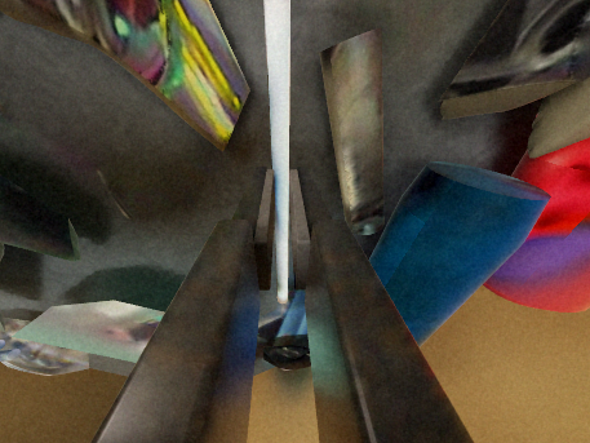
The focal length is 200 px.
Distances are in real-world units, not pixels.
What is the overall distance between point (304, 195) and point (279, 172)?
3.0 cm

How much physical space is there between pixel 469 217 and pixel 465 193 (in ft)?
0.05

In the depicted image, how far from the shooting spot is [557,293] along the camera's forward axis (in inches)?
6.21

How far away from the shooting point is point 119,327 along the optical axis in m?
0.22

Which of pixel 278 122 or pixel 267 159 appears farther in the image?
pixel 267 159

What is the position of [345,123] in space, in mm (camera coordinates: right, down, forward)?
(31, -63, 127)

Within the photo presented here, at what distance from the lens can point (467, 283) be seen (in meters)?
0.15

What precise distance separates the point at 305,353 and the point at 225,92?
38.1cm

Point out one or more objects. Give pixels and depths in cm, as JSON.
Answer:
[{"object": "white rod", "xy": [280, 101], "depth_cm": 7.1}, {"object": "blue cylinder", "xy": [449, 211], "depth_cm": 13.2}, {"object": "mottled grey cylinder", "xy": [362, 91], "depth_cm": 11.5}]

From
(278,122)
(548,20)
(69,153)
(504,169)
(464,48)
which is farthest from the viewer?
(504,169)

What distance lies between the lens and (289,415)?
1.349 feet

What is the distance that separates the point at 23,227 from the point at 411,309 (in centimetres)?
32.3

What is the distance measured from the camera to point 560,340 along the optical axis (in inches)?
9.43

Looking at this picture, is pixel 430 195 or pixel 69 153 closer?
pixel 430 195

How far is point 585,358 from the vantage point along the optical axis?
22.3 cm

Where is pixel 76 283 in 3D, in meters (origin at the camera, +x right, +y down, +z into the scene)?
(-0.315, 0.089, 0.263)

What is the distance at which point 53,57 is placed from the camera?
0.417ft

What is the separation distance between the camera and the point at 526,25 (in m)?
0.11
